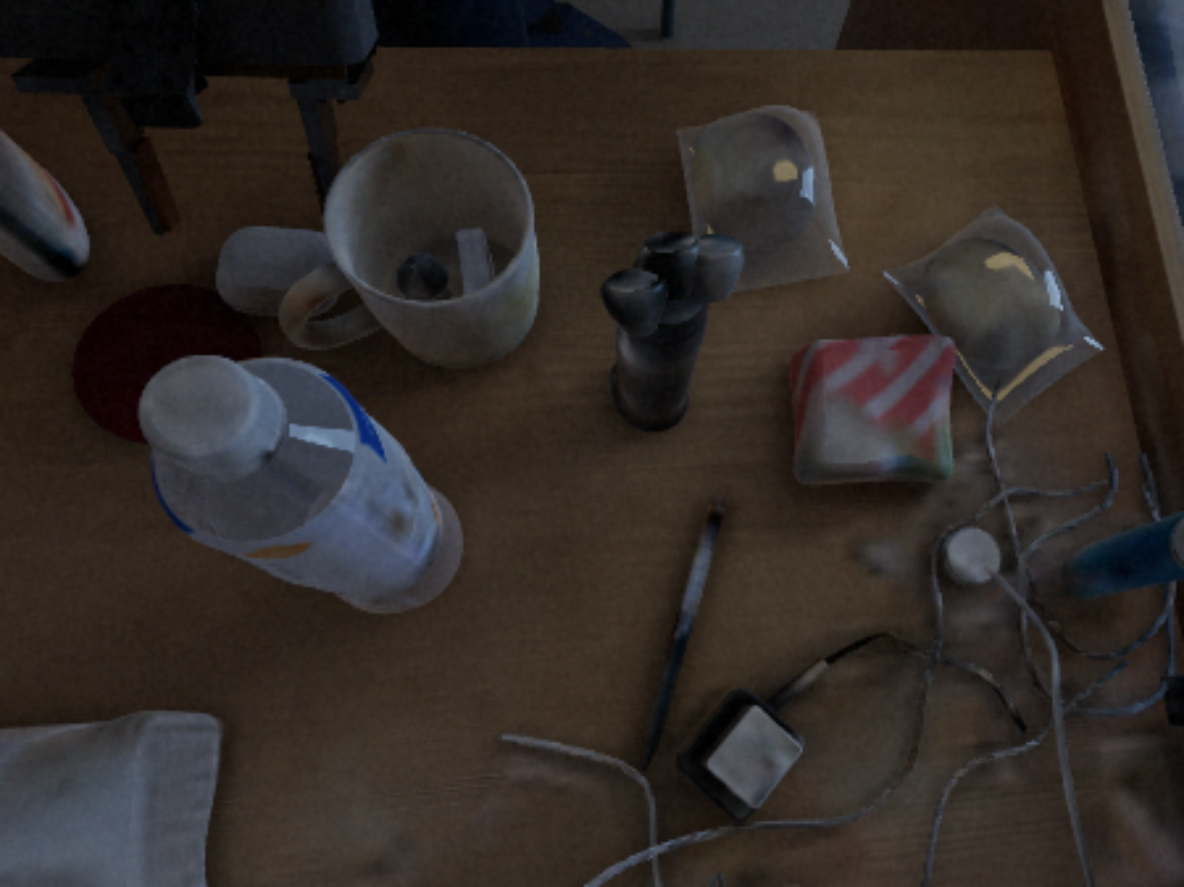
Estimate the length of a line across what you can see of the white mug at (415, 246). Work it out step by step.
Actual size: about 9.8 cm
Edge pixels: (402, 347), (432, 129)
Apparent size = sqrt((432 - 402)^2 + (347 - 129)^2) = 220 px
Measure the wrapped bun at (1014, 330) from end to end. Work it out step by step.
Actual size: about 9.6 cm
Edge pixels: (948, 239), (1053, 383)
Apparent size = sqrt((1053 - 948)^2 + (383 - 239)^2) = 178 px
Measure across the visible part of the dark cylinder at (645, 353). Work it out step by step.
Actual size: about 3.5 cm
Edge pixels: (615, 347), (694, 365)
Apparent size = sqrt((694 - 615)^2 + (365 - 347)^2) = 81 px
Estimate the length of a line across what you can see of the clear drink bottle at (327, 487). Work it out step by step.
Actual size: about 5.7 cm
Edge pixels: (253, 565), (385, 429)
Apparent size = sqrt((385 - 253)^2 + (565 - 429)^2) = 190 px
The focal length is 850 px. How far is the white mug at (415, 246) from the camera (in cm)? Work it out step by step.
Depth = focal length * actual size / apparent size = 850 * 9.8 / 220 = 37.9 cm
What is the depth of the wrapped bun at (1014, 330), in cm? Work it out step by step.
Depth = focal length * actual size / apparent size = 850 * 9.6 / 178 = 45.8 cm
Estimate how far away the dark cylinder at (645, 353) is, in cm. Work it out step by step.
Depth = focal length * actual size / apparent size = 850 * 3.5 / 81 = 36.7 cm
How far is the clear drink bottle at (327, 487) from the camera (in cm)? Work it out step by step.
Depth = focal length * actual size / apparent size = 850 * 5.7 / 190 = 25.5 cm
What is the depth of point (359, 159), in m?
0.36
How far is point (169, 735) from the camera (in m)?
0.33
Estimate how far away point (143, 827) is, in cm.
31.7
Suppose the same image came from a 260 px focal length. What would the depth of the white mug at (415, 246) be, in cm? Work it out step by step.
Depth = focal length * actual size / apparent size = 260 * 9.8 / 220 = 11.6 cm
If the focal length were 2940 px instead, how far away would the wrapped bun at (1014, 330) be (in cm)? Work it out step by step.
Depth = focal length * actual size / apparent size = 2940 * 9.6 / 178 = 158.6 cm
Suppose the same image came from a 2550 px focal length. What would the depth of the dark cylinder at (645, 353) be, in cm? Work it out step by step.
Depth = focal length * actual size / apparent size = 2550 * 3.5 / 81 = 110.2 cm
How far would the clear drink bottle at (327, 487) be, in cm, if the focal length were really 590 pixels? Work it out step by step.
Depth = focal length * actual size / apparent size = 590 * 5.7 / 190 = 17.7 cm
